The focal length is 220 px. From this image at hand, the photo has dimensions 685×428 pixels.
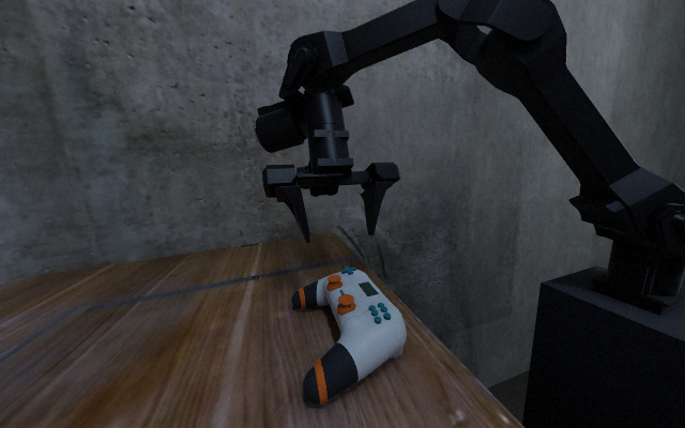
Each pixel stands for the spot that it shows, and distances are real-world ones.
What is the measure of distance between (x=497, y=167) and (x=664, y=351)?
28.69 inches

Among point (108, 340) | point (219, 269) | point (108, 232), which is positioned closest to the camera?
point (108, 340)

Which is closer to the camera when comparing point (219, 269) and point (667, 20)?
point (219, 269)

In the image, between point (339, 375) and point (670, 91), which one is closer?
point (339, 375)

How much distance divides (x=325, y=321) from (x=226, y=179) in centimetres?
47.4

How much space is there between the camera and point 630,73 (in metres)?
0.969

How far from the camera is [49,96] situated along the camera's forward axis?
1.507 ft

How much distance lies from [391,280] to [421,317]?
218 millimetres

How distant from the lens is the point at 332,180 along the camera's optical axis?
0.306 m

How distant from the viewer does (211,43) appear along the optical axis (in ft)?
1.718

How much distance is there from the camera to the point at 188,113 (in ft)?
1.747

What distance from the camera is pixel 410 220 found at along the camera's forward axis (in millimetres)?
761

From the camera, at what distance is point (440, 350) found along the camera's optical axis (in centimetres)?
22.7

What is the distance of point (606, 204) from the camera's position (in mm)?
257

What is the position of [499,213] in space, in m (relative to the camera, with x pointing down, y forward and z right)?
(-0.002, 0.875, 0.632)

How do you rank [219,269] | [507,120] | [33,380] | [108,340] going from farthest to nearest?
[507,120] > [219,269] > [108,340] > [33,380]

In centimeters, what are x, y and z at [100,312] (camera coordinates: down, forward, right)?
(15.2, 33.4, -37.3)

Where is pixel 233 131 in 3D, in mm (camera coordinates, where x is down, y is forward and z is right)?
(-216, 566, -283)

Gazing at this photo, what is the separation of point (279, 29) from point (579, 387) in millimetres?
912

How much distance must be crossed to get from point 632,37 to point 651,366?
147.0 centimetres

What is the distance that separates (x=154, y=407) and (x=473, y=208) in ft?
3.104

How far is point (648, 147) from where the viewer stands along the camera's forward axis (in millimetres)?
1092

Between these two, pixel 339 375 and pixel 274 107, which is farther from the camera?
pixel 274 107
